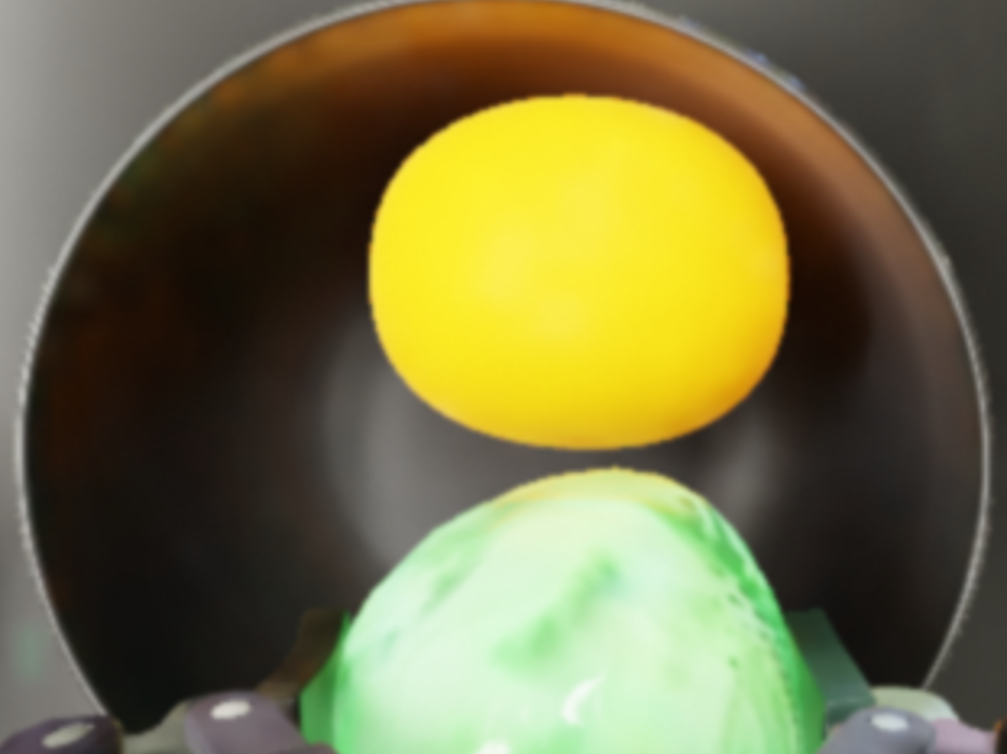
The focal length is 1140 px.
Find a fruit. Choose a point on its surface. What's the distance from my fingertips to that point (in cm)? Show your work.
Where the fingertips would meet: pixel (566, 647), depth ≈ 20.6 cm
Fruit: pixel (574, 325), depth ≈ 17.9 cm
Ahead = object depth - fingertip depth = 17.9 - 20.6 = -2.7 cm
Right of the fingertips ≈ 0.1 cm
Down from the fingertips ≈ -5.3 cm
Straight-line distance = sqrt(ahead^2 + right^2 + down^2) = sqrt((-2.7)^2 + 0.1^2 + (-5.3)^2) = 5.9 cm
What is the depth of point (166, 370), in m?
0.23
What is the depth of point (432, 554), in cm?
17.7
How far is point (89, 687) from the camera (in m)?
0.21
